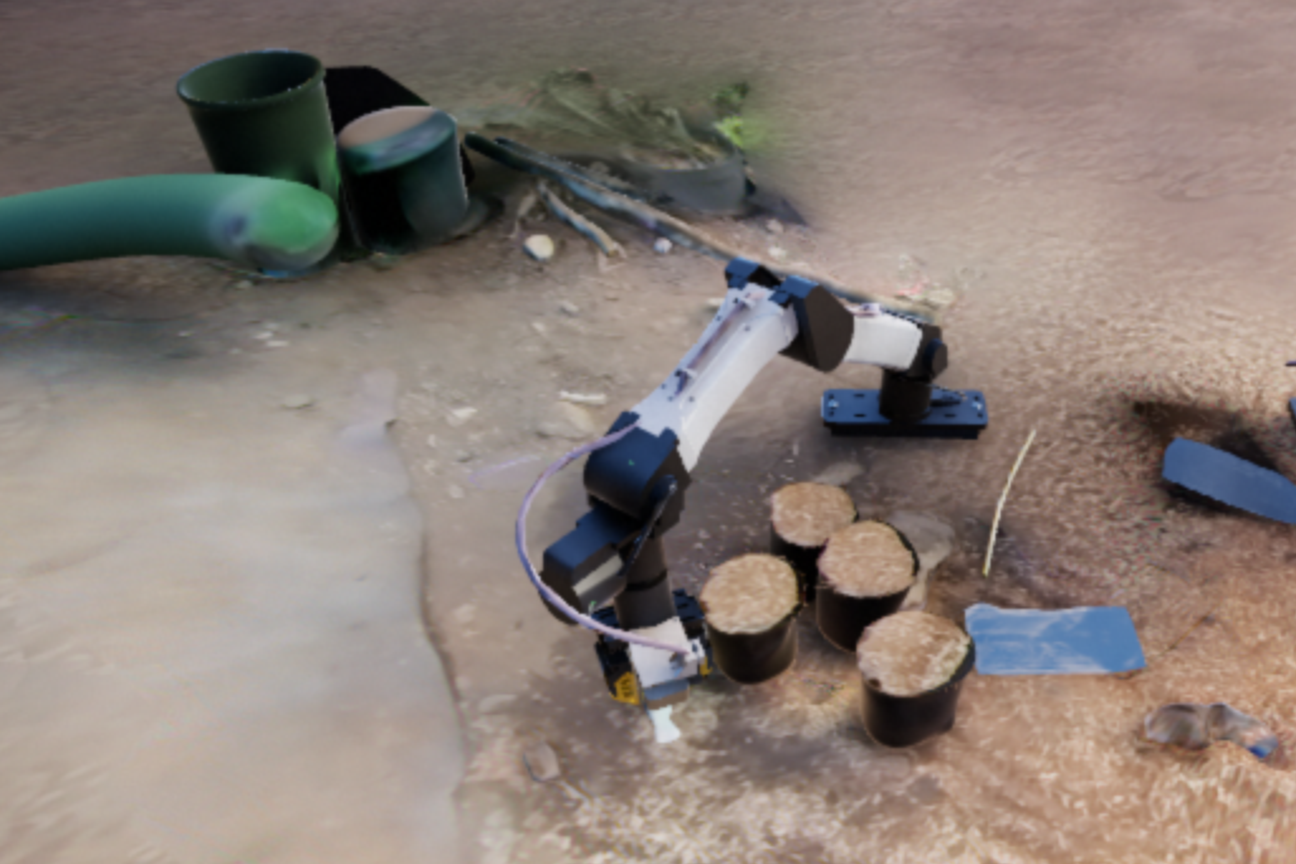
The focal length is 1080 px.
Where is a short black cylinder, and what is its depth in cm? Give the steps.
Position in the image: (925, 660)
Opposite edges: (915, 612), (915, 744)
Apparent size = 744 - 612 = 132 px
True size ~ 12.5 cm
Depth = focal length * true size / apparent size = 1080 * 12.5 / 132 = 102.3 cm
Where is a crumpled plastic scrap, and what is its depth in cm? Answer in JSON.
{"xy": [1188, 726], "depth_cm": 98.1}
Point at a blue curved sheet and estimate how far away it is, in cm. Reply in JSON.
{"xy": [1282, 493], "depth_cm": 122.8}
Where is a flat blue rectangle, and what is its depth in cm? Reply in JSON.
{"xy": [1011, 655], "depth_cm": 109.7}
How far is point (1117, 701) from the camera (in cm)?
104.4
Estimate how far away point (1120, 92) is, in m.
2.023
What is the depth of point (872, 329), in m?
1.142
